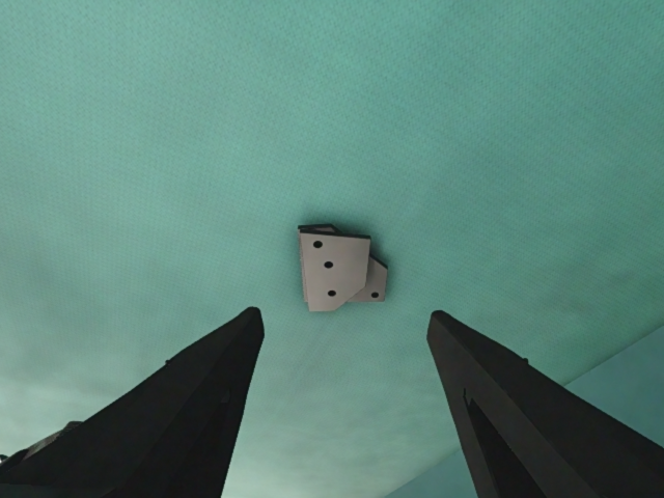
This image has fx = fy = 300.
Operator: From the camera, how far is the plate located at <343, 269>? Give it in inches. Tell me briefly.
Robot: The z-distance from the camera to the plate located at <343, 269> is 6.9 inches.
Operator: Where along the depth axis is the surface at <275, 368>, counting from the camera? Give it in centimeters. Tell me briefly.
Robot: The surface at <275, 368> lies at roughly 25.5 centimeters from the camera.
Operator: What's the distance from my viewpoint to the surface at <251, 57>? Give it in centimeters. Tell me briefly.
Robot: The surface at <251, 57> is at a depth of 12.4 centimeters.
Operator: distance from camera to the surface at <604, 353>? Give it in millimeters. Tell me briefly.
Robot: The estimated depth of the surface at <604, 353> from the camera is 238 millimeters.
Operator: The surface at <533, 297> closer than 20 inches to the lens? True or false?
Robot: True.
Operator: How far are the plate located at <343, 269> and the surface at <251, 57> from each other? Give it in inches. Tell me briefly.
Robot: The distance of the plate located at <343, 269> from the surface at <251, 57> is about 4.4 inches.
